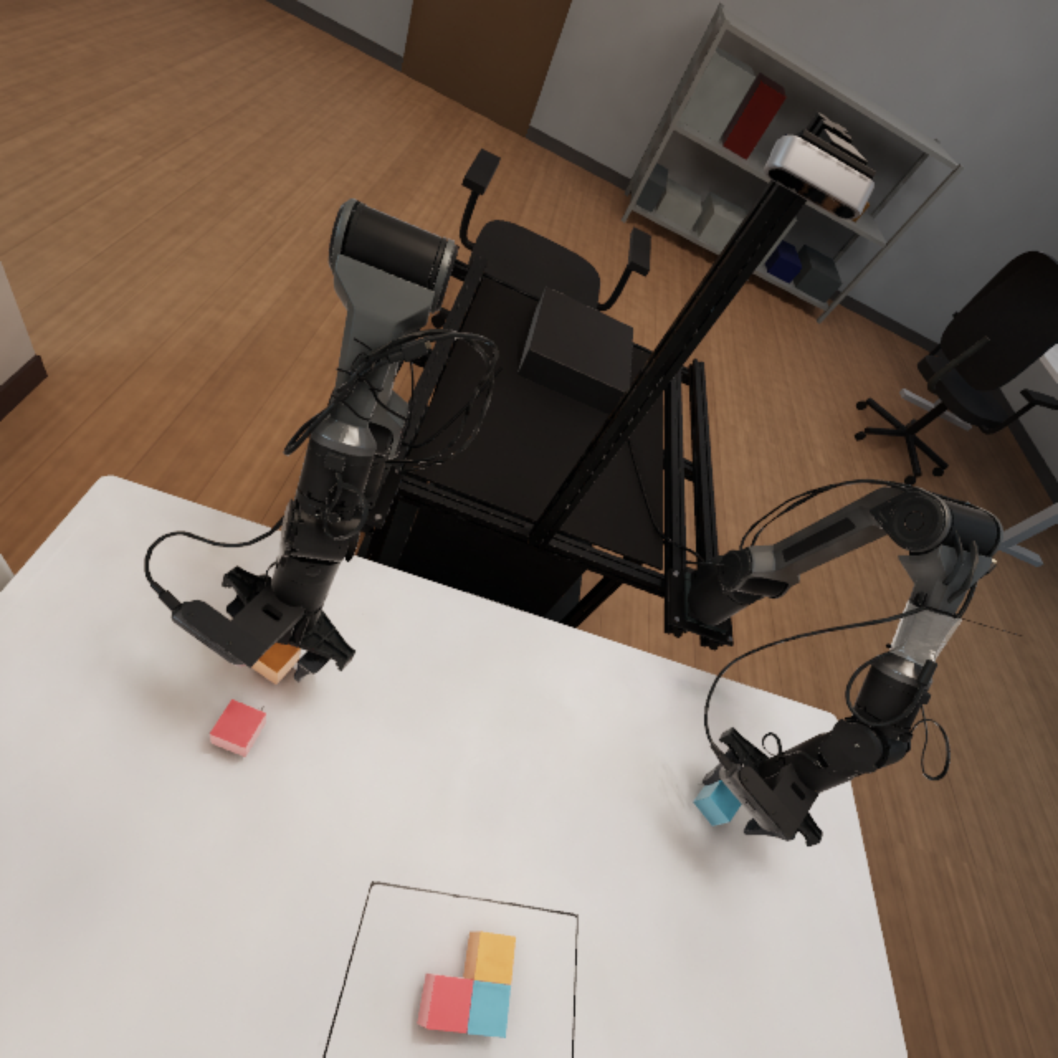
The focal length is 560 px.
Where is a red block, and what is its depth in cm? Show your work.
Location: (247, 719)
Edge pixels: (225, 748), (250, 706)
Apparent size = √((250 − 225)² + (748 − 706)²) = 49 px
True size ≈ 5.0 cm
Depth = focal length × true size / apparent size = 560 × 5.0 / 49 = 57.1 cm
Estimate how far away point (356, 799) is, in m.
0.643
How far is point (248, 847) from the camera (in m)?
0.583
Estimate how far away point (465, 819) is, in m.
0.675
